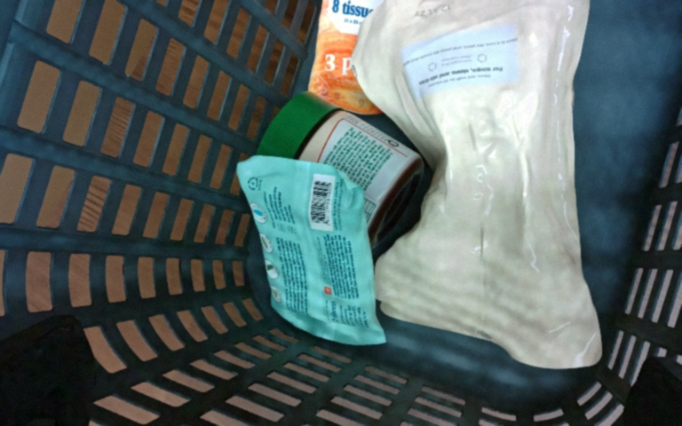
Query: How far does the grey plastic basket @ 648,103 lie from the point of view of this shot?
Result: 37 cm
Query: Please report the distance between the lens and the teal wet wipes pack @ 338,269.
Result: 35 cm
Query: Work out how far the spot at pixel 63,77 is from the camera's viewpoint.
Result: 24 cm
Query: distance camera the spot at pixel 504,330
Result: 35 cm
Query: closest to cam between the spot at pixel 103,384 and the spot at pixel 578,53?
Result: the spot at pixel 103,384
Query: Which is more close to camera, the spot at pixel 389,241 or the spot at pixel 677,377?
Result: the spot at pixel 677,377
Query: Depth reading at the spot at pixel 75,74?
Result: 25 cm
